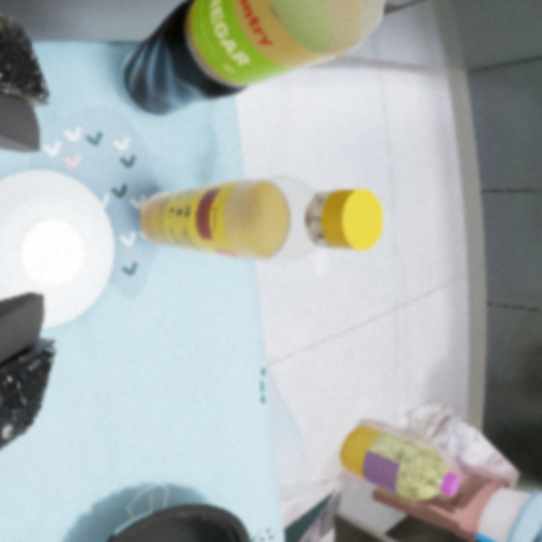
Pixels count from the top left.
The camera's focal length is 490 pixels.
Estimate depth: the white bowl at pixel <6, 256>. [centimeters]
26.6cm
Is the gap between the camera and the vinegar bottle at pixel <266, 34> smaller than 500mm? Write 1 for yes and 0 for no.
1
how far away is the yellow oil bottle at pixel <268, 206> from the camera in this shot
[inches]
9.1in
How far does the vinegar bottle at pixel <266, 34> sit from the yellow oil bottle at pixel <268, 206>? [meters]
0.081m
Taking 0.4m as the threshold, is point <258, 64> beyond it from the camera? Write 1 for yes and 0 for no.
0
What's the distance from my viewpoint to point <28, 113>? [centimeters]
15.6cm
